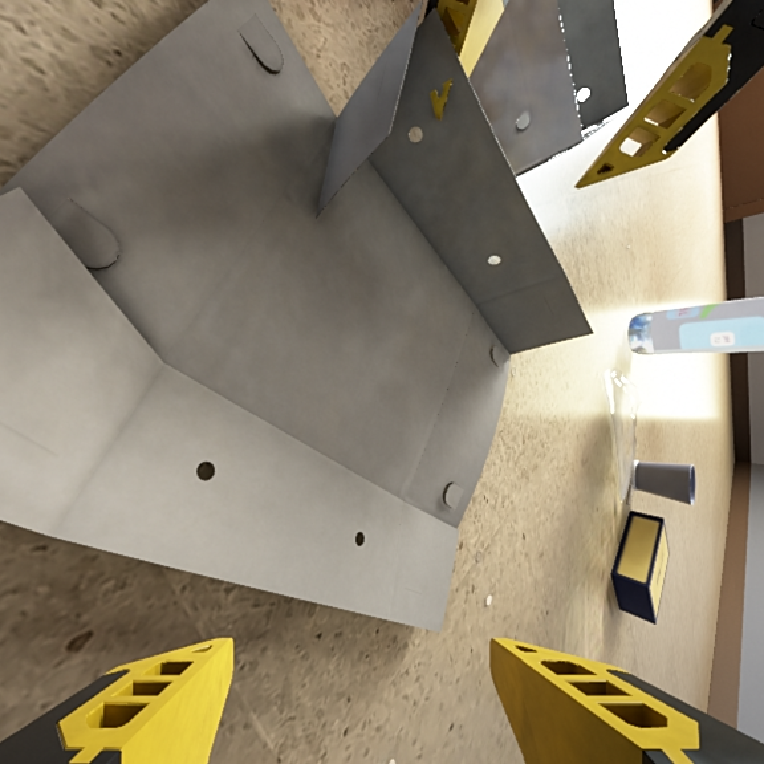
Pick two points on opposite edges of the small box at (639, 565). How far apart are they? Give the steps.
Actual span ≈ 18.4 cm
Edges: (630, 613), (649, 514)
Span in the image = √((649 − 630)² + (613 − 514)²) = 101 px
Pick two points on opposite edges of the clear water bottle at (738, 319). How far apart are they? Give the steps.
Actual span ≈ 8.8 cm
Edges: (737, 299), (740, 351)
Span in the image = √((740 − 737)² + (351 − 299)²) = 52 px
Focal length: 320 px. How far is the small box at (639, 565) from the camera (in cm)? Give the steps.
Distance = focal length × actual span / span in the image = 320 × 18.4 / 101 = 58.3 cm
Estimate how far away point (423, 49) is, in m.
0.174
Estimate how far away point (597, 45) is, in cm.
37.9
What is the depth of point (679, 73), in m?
0.136
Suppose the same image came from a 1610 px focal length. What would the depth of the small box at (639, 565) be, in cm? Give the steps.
Distance = focal length × actual span / span in the image = 1610 × 18.4 / 101 = 293.3 cm
